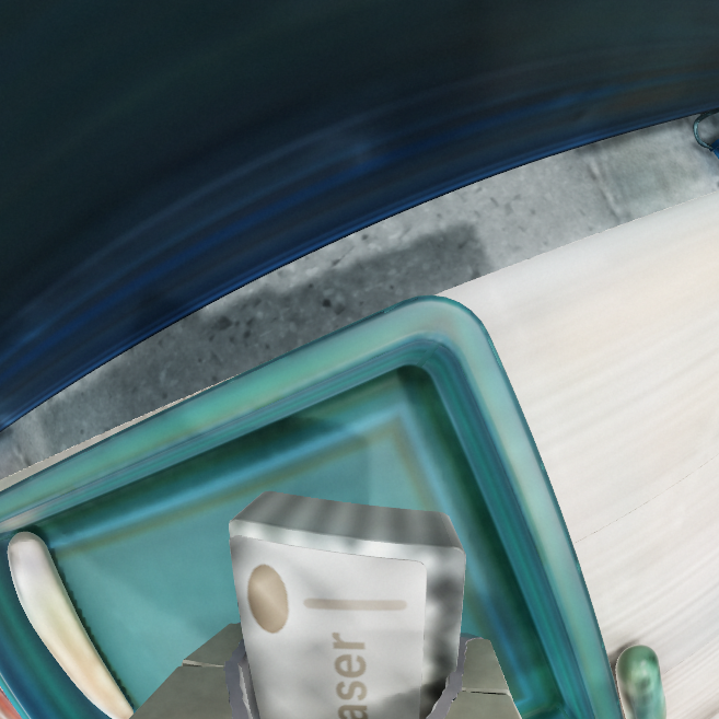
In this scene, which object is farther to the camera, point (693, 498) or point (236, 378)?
point (693, 498)

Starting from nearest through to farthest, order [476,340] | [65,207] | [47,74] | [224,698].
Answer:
[224,698], [476,340], [47,74], [65,207]

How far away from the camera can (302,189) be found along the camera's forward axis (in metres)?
0.47

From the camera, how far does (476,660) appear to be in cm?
10.0

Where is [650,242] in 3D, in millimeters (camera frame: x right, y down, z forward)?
(169, -68, 200)

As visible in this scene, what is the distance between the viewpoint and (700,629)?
0.591ft

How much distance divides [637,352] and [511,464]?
12.8 centimetres

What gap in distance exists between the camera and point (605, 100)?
0.49m

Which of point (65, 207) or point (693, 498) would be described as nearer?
point (693, 498)

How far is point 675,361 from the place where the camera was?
0.640 ft

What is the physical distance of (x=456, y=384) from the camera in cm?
14.9

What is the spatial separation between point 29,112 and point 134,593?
310 mm

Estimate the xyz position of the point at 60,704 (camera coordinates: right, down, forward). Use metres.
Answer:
(-0.197, 0.225, 0.163)

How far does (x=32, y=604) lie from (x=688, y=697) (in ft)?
1.49

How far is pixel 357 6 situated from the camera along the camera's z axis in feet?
0.76

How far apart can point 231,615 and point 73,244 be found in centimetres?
36.1

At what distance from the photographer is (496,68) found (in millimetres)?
359
